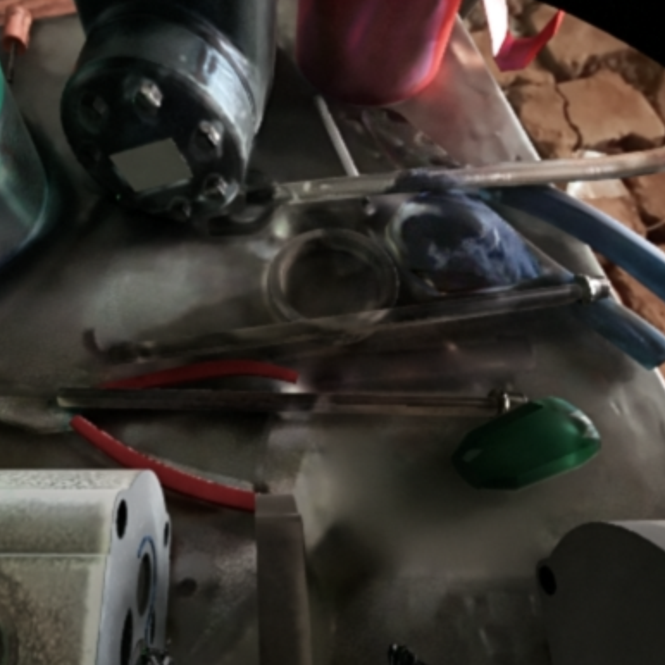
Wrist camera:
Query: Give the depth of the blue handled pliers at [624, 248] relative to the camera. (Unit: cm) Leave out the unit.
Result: 26.1
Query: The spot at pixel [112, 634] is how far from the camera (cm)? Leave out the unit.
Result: 10.0
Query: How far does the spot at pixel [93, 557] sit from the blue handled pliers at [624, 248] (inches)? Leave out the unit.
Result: 10.4
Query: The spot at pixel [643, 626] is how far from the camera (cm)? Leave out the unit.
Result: 13.8
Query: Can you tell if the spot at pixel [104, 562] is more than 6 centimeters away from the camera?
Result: yes
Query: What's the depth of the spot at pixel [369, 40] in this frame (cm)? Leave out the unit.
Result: 28.0
